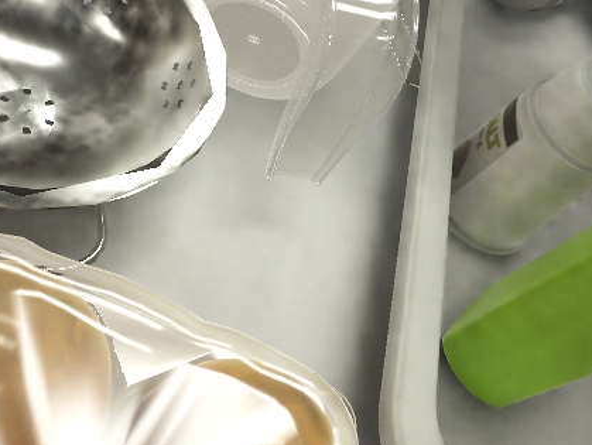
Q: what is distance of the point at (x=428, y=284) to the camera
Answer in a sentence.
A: It's 18cm away.
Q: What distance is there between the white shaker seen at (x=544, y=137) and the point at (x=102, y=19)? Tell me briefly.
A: Close to 14cm.
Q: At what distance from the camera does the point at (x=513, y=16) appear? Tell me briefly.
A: About 31cm.
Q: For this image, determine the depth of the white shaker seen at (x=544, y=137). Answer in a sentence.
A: The white shaker seen at (x=544, y=137) sits about 19cm away.
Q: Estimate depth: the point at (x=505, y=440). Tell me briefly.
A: 19cm.
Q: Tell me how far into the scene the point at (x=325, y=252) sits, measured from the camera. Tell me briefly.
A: 21cm.
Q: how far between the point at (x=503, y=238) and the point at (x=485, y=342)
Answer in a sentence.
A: They're about 5cm apart.
